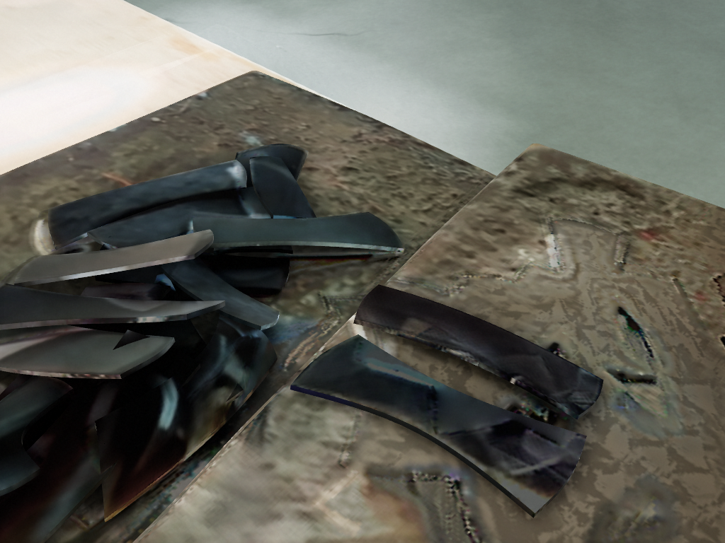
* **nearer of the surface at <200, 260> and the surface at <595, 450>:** the surface at <595, 450>
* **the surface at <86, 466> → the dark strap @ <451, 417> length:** 7.5 cm
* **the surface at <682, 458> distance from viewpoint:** 18.1 cm
